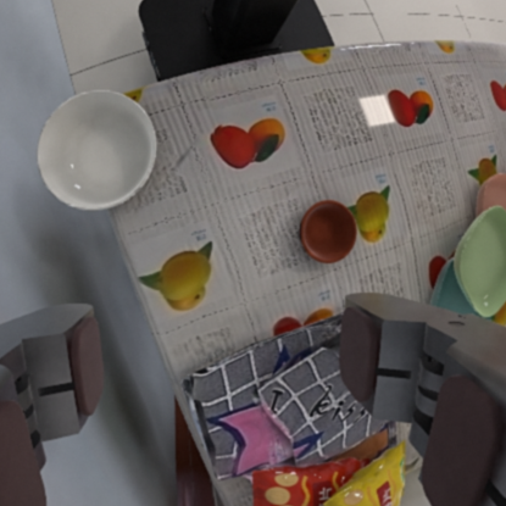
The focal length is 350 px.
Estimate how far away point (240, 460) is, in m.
0.43
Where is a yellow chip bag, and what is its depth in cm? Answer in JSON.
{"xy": [377, 496], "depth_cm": 38.7}
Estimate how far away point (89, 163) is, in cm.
38.3
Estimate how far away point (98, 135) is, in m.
0.38
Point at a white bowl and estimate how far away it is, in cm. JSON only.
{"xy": [95, 163], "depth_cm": 38.4}
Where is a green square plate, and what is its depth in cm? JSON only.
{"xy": [494, 276], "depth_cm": 42.4}
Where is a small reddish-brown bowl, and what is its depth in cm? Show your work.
Location: (335, 226)
Edges: (328, 199), (328, 263)
Span in pixels = 263 - 199 = 64 px
Physical span: about 7.4 cm
Depth = focal length * physical span / span in pixels = 350 * 7.4 / 64 = 40.5 cm
